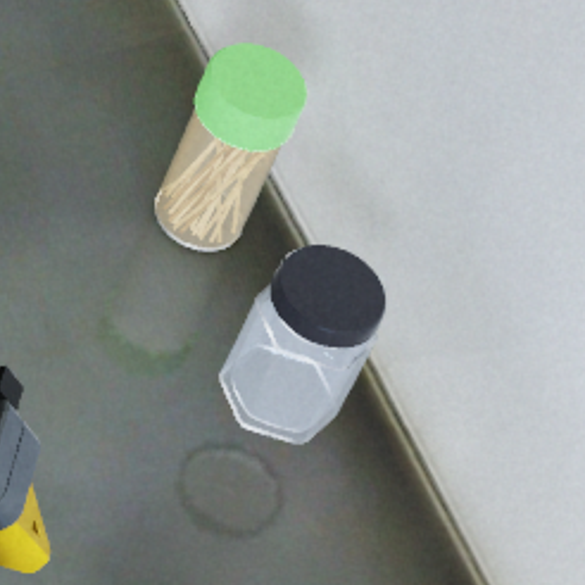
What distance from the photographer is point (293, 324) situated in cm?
136.5

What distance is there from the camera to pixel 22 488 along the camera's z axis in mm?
1097

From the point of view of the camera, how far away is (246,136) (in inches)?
55.57

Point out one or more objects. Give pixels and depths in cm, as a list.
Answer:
- jar lid (341, 291): 137.6 cm
- toothpick container (219, 193): 144.2 cm
- green lid (253, 79): 141.7 cm
- empty clear jar (267, 384): 139.0 cm

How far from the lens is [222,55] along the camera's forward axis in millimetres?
1421
